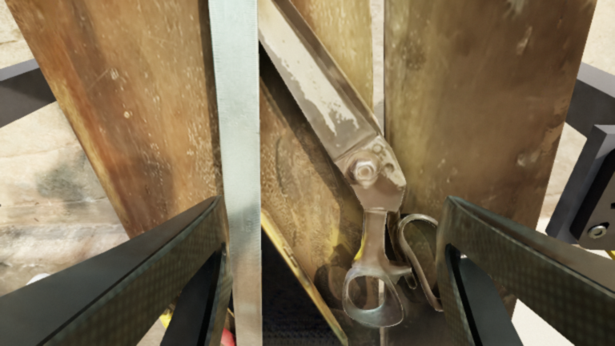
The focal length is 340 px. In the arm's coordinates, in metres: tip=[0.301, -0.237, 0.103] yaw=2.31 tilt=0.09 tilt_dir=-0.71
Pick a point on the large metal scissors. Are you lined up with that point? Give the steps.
Large metal scissors: pixel (326, 86)
Where the gripper would land: (337, 85)
Offset right in the picture ≈ -0.006 m
Offset up in the picture ≈ 0.000 m
Picture right, in the arm's axes = (cos(yaw), sin(yaw)) = (cos(2.31), sin(2.31)) = (-0.674, 0.739)
Picture up, in the arm's axes = (-sin(yaw), cos(yaw)) = (-0.739, -0.674)
Move = offset right × picture right + offset up × picture up = -0.006 × (-0.674, 0.739) + 0.000 × (-0.739, -0.674) = (0.004, -0.004) m
Target = tip + move = (0.301, -0.237) + (0.004, -0.004) = (0.305, -0.241) m
Length of the move = √(0.004² + (-0.004)²) = 0.006 m
Lined up (within 0.02 m)? 0.006 < 0.02, so yes
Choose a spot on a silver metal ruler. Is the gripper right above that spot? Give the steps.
Silver metal ruler: pixel (243, 68)
Where the gripper would land: (337, 85)
Offset right in the picture ≈ -0.048 m
Offset up in the picture ≈ 0.010 m
Picture right, in the arm's axes = (cos(yaw), sin(yaw)) = (cos(2.31), sin(2.31)) = (-0.674, 0.739)
Picture up, in the arm's axes = (-sin(yaw), cos(yaw)) = (-0.739, -0.674)
Move = offset right × picture right + offset up × picture up = -0.048 × (-0.674, 0.739) + 0.010 × (-0.739, -0.674) = (0.025, -0.042) m
Target = tip + move = (0.301, -0.237) + (0.025, -0.042) = (0.326, -0.279) m
Length of the move = √(0.025² + (-0.042)²) = 0.049 m
Lined up (within 0.02 m)? 0.049 ≥ 0.02, so no
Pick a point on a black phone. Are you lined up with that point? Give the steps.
Black phone: pixel (282, 312)
Where the gripper would land: (337, 85)
Offset right in the picture ≈ -0.037 m
Offset up in the picture ≈ -0.191 m
Picture right, in the arm's axes = (cos(yaw), sin(yaw)) = (cos(2.31), sin(2.31)) = (-0.674, 0.739)
Picture up, in the arm's axes = (-sin(yaw), cos(yaw)) = (-0.739, -0.674)
Move = offset right × picture right + offset up × picture up = -0.037 × (-0.674, 0.739) + (-0.191) × (-0.739, -0.674) = (0.166, 0.101) m
Target = tip + move = (0.301, -0.237) + (0.166, 0.101) = (0.467, -0.136) m
Length of the move = √(0.166² + 0.101²) = 0.194 m
Lined up (within 0.02 m)? 0.194 ≥ 0.02, so no
